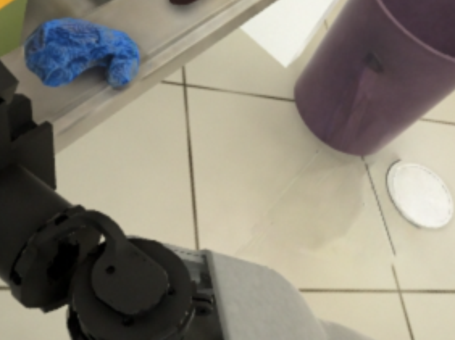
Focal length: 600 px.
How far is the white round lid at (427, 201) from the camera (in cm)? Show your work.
Physical span: about 21.8 cm
Opposite edges: (396, 170), (448, 222)
Apparent span = sqrt((448 - 396)^2 + (222 - 170)^2) = 74 px
Distance = focal length * physical span / apparent span = 600 * 21.8 / 74 = 176.8 cm
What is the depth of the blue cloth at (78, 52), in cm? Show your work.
Physical span: about 11.6 cm
Opposite edges: (24, 52), (138, 52)
Apparent span = 138 - 24 = 114 px
Distance = focal length * physical span / apparent span = 600 * 11.6 / 114 = 61.1 cm
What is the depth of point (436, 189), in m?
1.91
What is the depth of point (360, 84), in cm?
162.9
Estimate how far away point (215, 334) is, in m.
0.37
